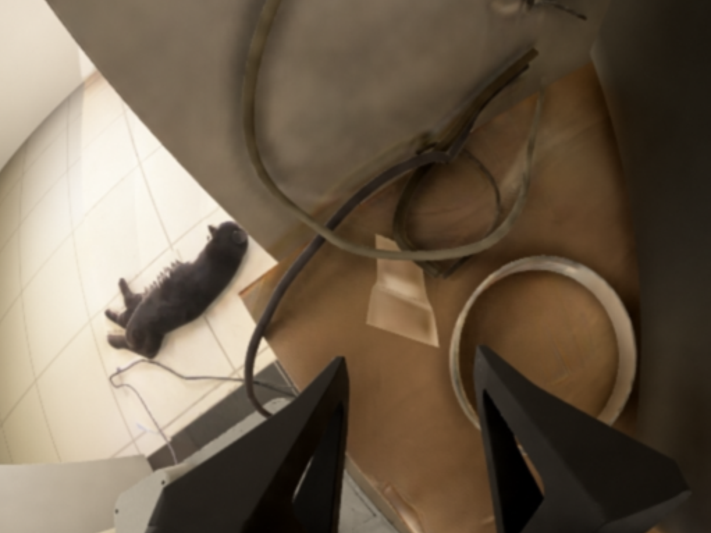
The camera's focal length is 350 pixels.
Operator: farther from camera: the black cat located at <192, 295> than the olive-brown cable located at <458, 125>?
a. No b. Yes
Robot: b. Yes
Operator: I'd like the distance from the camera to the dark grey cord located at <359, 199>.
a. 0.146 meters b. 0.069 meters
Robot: a. 0.146 meters
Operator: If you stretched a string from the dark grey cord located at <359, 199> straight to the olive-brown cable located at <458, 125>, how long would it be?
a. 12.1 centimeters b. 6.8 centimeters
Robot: b. 6.8 centimeters
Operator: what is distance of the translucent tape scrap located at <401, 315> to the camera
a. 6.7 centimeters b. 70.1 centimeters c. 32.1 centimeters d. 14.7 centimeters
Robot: d. 14.7 centimeters
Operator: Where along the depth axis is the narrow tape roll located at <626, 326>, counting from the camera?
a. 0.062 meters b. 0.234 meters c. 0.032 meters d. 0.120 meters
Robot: d. 0.120 meters
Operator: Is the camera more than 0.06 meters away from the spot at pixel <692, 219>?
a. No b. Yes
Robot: b. Yes
